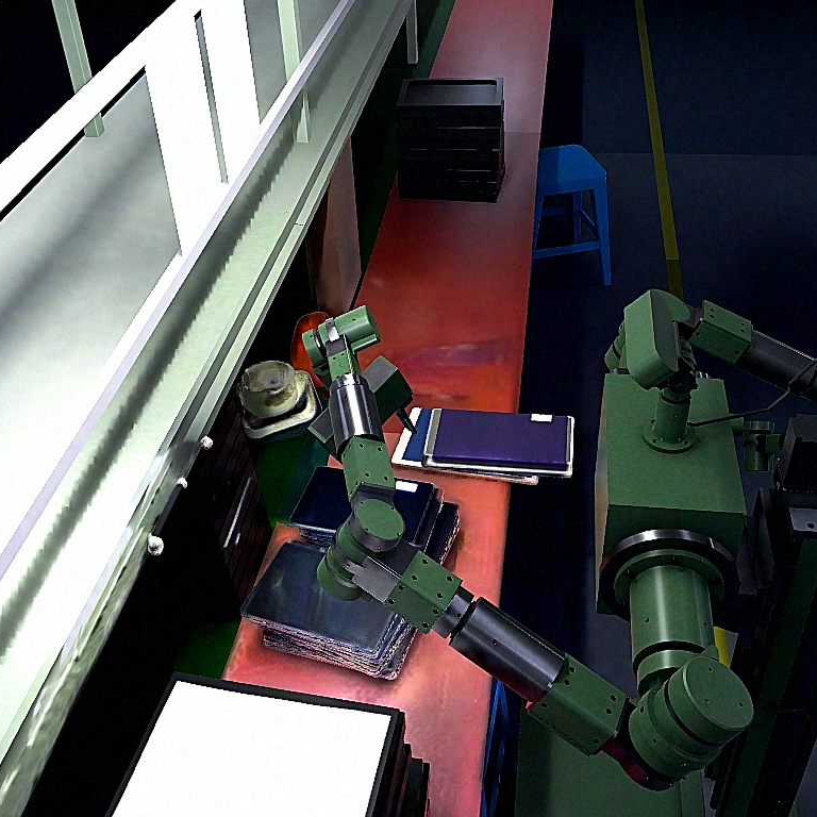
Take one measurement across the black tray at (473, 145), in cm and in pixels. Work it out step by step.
Real size ≈ 28.6 cm
Opposite edges: (397, 145), (499, 142)
Apparent size = √((499 − 397)² + (145 − 142)²) = 102 px
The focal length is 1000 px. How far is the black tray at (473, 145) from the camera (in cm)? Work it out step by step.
Distance = focal length × real size ÷ apparent size = 1000 × 28.6 ÷ 102 = 280.4 cm
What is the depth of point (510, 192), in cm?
295.4
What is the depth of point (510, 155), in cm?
315.3
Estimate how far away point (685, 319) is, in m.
1.595
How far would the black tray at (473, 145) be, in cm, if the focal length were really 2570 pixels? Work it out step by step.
Distance = focal length × real size ÷ apparent size = 2570 × 28.6 ÷ 102 = 720.6 cm
